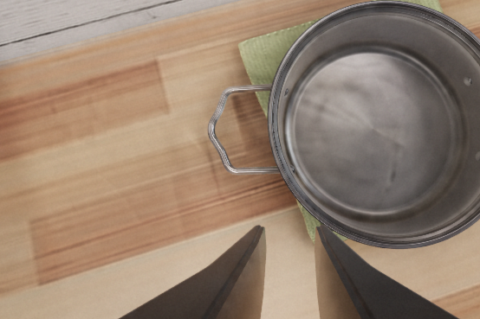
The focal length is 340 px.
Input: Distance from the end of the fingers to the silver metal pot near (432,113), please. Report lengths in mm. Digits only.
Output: 101
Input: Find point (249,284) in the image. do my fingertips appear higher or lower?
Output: higher
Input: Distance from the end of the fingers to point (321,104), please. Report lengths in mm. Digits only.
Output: 77
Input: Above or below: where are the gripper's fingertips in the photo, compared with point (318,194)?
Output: below
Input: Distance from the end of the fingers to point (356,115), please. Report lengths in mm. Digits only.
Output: 79
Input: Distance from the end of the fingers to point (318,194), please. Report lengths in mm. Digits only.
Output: 56
